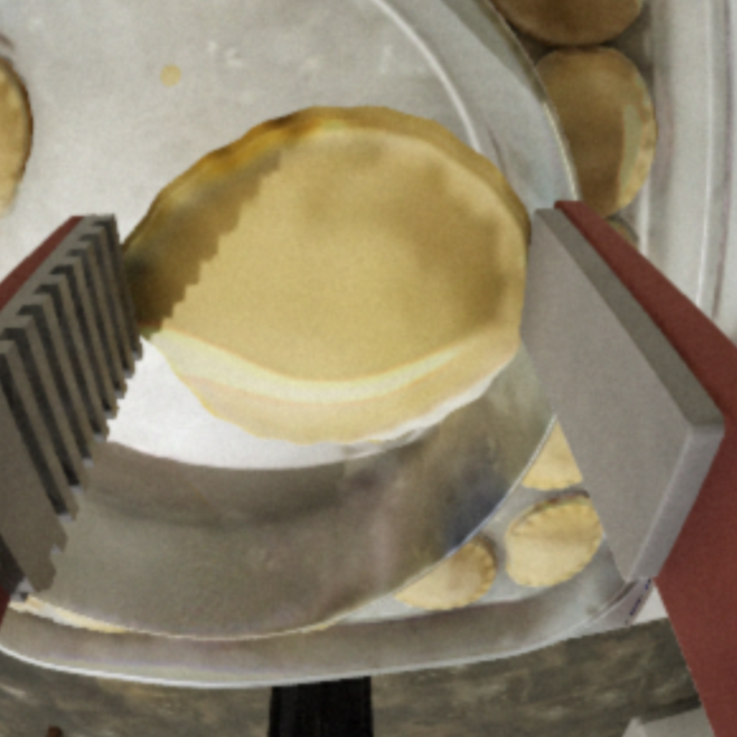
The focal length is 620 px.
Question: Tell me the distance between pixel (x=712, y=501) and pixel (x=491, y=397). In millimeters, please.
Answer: Roughly 159 millimeters

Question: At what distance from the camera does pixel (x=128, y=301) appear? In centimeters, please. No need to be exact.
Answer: Roughly 7 centimeters

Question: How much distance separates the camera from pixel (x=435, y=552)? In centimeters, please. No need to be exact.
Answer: Roughly 20 centimeters

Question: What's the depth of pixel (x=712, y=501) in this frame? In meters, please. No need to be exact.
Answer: Roughly 0.04 meters

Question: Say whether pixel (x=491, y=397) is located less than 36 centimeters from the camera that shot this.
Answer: Yes

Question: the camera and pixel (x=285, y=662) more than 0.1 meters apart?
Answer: Yes

